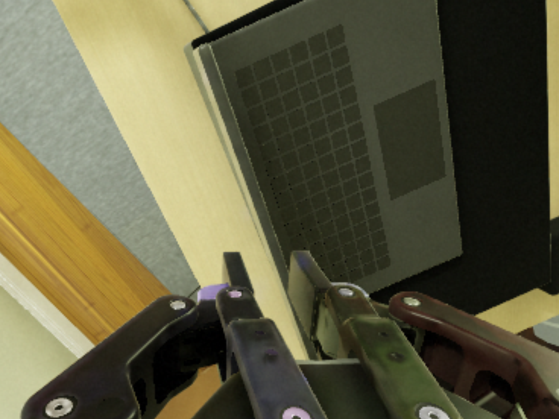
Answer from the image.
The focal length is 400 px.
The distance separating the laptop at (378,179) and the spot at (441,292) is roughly 0.211 meters.
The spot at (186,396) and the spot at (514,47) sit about 1.578 meters from each other.
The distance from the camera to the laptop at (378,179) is 0.484 meters.
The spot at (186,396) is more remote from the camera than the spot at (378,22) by 1.143 meters.
